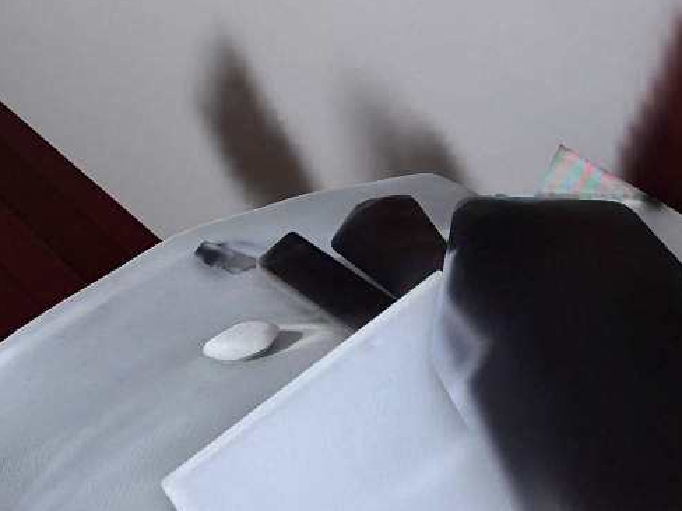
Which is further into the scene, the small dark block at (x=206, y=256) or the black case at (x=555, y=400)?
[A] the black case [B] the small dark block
B

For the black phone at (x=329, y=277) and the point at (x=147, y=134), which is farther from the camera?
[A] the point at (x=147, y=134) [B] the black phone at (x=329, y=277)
A

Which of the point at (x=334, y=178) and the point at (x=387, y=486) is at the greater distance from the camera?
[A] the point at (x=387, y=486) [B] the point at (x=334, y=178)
B

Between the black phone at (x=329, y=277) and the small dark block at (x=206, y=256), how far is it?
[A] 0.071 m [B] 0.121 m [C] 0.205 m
B

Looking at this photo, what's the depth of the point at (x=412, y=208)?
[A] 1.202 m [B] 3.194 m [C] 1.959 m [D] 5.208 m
A

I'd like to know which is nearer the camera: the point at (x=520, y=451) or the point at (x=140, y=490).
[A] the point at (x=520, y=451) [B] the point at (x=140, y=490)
A

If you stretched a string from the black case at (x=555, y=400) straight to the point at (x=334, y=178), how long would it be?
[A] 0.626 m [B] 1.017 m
B

